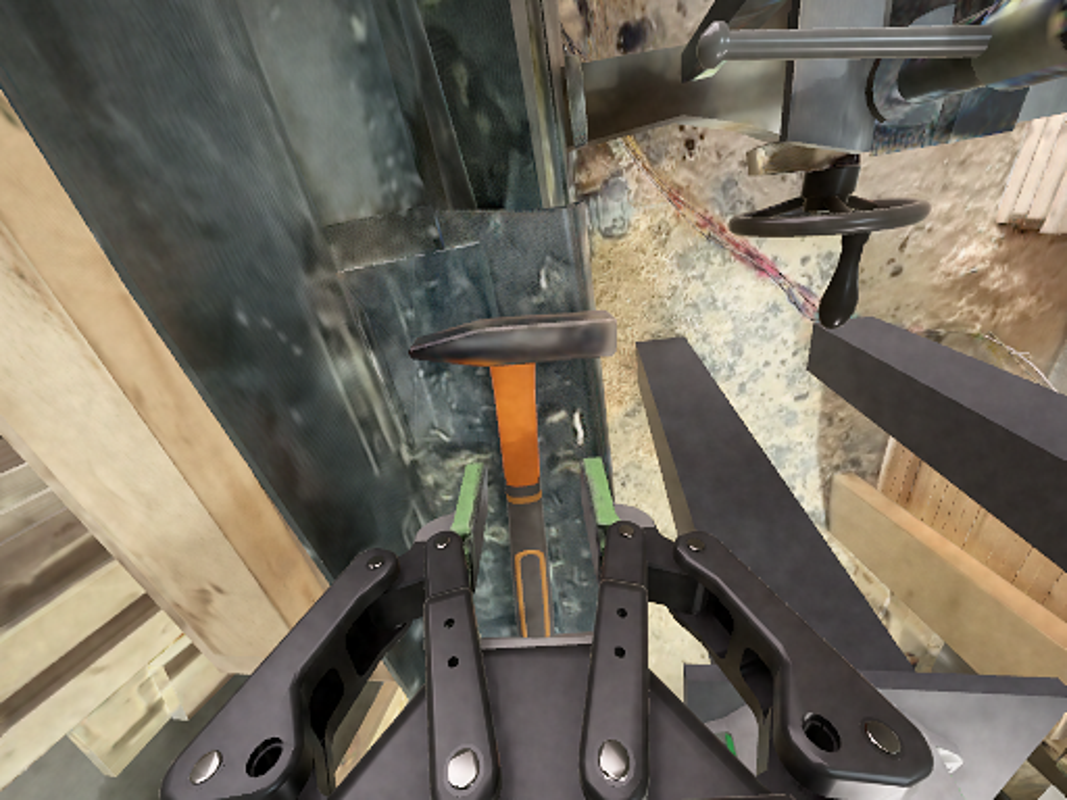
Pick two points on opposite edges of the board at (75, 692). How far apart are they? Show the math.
Actual size ≈ 9.1 cm
Edge pixels: (62, 676), (91, 710)
Size in the image = √((91 - 62)² + (710 - 676)²) = 45 px
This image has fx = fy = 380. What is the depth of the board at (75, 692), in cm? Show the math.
Depth = focal length × actual size / size in the image = 380 × 9.1 / 45 = 76.8 cm
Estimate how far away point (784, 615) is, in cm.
8.9
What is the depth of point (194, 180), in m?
0.129
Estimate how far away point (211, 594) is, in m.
0.240
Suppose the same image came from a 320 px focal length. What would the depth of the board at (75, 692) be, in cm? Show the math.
Depth = focal length × actual size / size in the image = 320 × 9.1 / 45 = 64.7 cm
